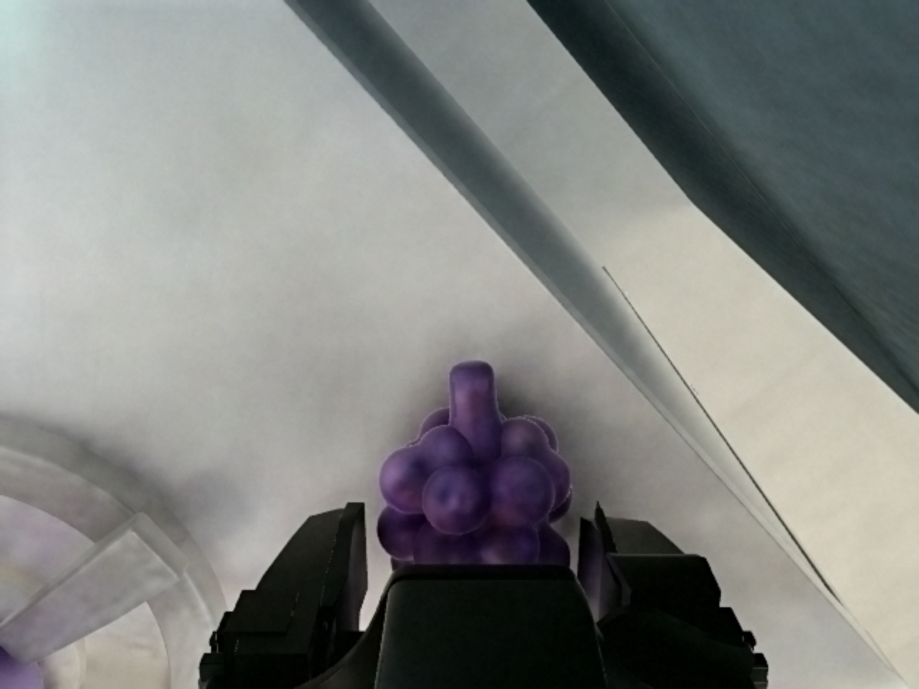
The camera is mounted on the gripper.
how far is the hand from the spot at (75, 388) at the finger tips
=> It's 10.3 cm.
Ignoring left-right and up-down, how far ahead of the fingers along the tool axis is the spot at (326, 366)?
=> The spot at (326, 366) is 2.2 cm ahead.
Given the gripper's current pointing direction, how far ahead of the fingertips is the spot at (43, 327)?
=> Roughly 2.2 cm ahead of the tips.
Give the two-axis move, ignoring depth, that centers the gripper on the spot at (326, 366).
=> 3.5 cm left and 3.5 cm up, roughly.
Quick one: lateral offset from the jaws to the spot at (43, 327)?
=> 10.2 cm left, more or less.
